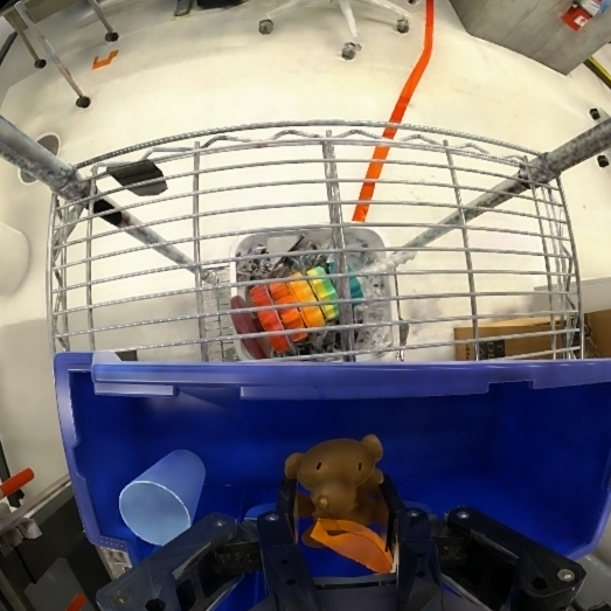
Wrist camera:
The brown toy @ (353, 477) sits 12.1 cm from the camera.
The light blue cup @ (168, 498) sits 19.7 cm from the camera.
The point at (518, 591) sits 4.6 cm from the camera.
The white bucket @ (0, 254) sits 72.9 cm from the camera.
The point at (321, 466) sits 12.3 cm from the camera.
The point at (458, 451) sits 23.7 cm from the camera.
Going straight from the white bucket @ (0, 254) to the light blue cup @ (168, 498) covers 112.3 cm.
In terms of distance to the camera, between the point at (506, 514) and the point at (255, 596) the larger belongs to the point at (506, 514).
